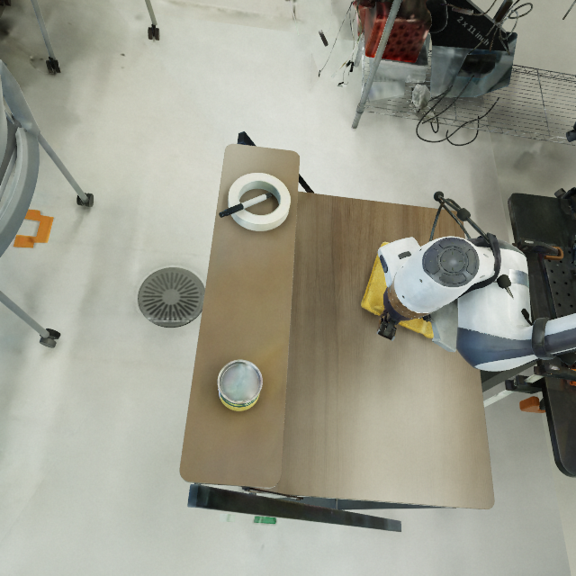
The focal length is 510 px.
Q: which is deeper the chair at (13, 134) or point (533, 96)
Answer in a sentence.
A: In terms of distance to the camera, between the chair at (13, 134) and point (533, 96) the larger belongs to point (533, 96).
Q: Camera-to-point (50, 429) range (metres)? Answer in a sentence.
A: Relative to the camera, point (50, 429) sits at a depth of 1.51 m.
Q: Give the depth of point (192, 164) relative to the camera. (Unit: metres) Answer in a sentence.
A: The range from the camera to point (192, 164) is 2.01 m.
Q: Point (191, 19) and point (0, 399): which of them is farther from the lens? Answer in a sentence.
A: Of point (191, 19) and point (0, 399), the more distant from the viewpoint is point (191, 19).
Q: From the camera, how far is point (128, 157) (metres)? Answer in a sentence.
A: Judging by eye, point (128, 157) is 1.98 m from the camera.
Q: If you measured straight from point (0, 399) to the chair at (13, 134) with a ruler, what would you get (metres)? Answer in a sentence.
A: A string stretched from point (0, 399) to the chair at (13, 134) would measure 0.78 m.
